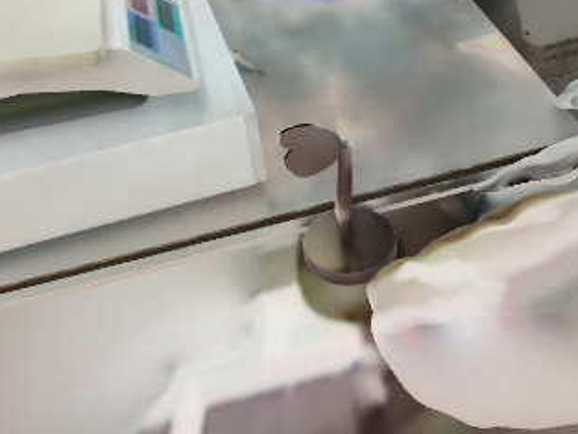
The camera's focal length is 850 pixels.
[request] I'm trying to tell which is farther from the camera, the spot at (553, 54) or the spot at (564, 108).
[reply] Of the spot at (553, 54) and the spot at (564, 108), the one with the larger depth is the spot at (553, 54).
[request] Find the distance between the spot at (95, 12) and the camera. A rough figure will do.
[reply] From where the picture was taken, the spot at (95, 12) is about 89 centimetres away.
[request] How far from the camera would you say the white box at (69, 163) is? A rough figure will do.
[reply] In this image, the depth of the white box at (69, 163) is roughly 89 centimetres.
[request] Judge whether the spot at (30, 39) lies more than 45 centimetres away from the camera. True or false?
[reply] true
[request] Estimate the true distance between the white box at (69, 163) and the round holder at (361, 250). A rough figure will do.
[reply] Going straight from the white box at (69, 163) to the round holder at (361, 250) covers 31 centimetres.
